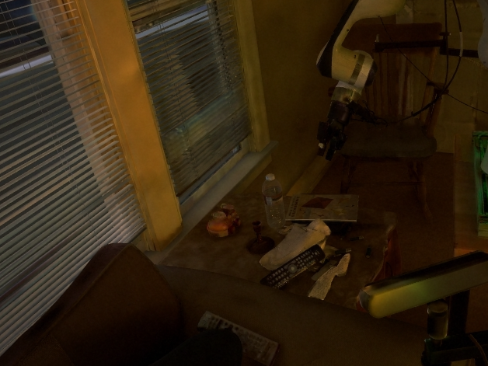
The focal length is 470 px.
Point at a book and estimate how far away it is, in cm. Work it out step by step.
Position in the image: (340, 210)
Opposite edges: (289, 206), (357, 208)
Span in the image = √((357 - 289)² + (208 - 206)²) = 68 px
True span ≈ 22.6 cm
Depth = focal length · true span / span in the image = 470 · 22.6 / 68 = 156.2 cm
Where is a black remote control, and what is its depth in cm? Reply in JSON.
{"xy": [272, 280], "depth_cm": 130.7}
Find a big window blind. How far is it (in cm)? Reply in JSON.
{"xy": [13, 336], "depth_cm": 117.9}
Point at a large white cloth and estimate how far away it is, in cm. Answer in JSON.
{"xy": [299, 235], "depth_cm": 142.8}
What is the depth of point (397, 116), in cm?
254.5
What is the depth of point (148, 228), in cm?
157.9
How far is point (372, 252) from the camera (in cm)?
141.1
